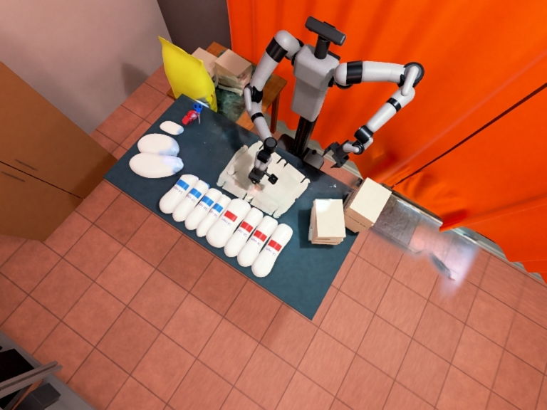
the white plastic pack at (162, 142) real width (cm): 13
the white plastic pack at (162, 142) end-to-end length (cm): 23
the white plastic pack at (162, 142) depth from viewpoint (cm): 145
